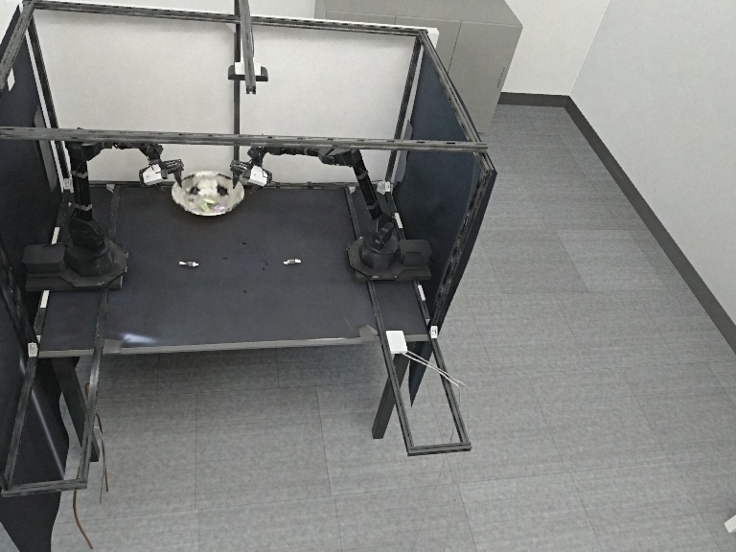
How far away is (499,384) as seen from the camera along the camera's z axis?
9.464 feet

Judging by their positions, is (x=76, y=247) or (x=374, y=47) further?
(x=374, y=47)

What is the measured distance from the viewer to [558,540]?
94.94 inches

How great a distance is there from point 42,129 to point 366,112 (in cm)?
120.2

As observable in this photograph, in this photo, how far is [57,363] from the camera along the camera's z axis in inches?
74.58

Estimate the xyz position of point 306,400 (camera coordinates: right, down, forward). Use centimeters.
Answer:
(-26.3, 52.8, 266.8)

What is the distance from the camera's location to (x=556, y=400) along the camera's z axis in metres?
2.874

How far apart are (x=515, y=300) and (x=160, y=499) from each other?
194.9 centimetres

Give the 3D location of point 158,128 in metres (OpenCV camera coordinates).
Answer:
(-0.736, -0.517, 2.204)

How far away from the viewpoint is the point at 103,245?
1.930 metres

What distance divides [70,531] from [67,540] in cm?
2.9

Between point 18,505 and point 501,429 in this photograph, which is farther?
point 501,429

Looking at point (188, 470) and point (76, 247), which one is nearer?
point (76, 247)

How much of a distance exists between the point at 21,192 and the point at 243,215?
720 millimetres

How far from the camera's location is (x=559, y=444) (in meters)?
2.712

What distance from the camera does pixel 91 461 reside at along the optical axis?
2333 mm

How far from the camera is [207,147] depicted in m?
2.292
